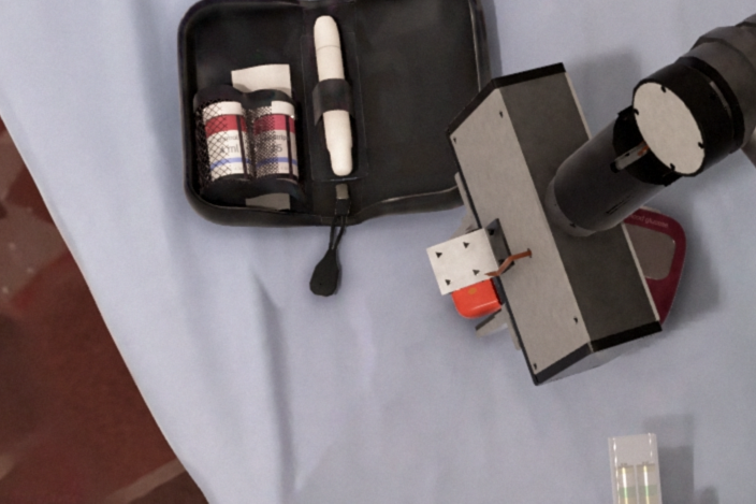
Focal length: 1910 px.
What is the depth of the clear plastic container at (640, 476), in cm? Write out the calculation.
Actual size ≈ 2.6 cm
Edges: (611, 472), (659, 468)
Size in pixels = √((659 − 611)² + (472 − 468)²) = 48 px
Distance = focal length × actual size ÷ size in pixels = 1910 × 2.6 ÷ 48 = 103.5 cm
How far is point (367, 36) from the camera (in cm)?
120.8
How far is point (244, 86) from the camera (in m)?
1.191
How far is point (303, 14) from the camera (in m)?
1.213
